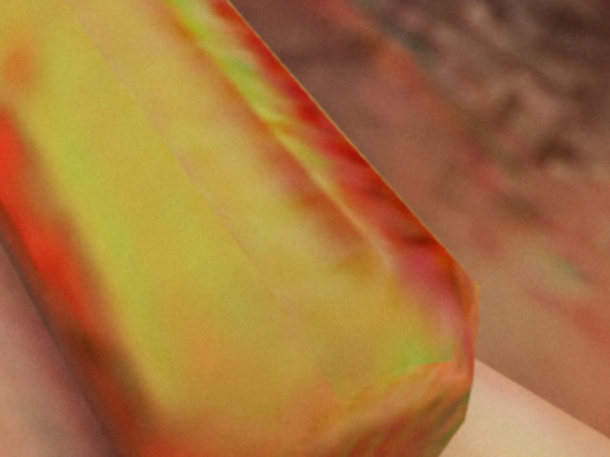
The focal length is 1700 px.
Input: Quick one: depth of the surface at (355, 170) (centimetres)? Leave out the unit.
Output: 13.3
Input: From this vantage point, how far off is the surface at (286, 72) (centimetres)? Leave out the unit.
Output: 14.2
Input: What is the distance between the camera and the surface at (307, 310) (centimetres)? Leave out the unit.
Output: 12.2
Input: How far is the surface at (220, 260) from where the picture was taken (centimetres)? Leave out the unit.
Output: 12.5
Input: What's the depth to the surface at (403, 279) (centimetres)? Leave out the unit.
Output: 12.5
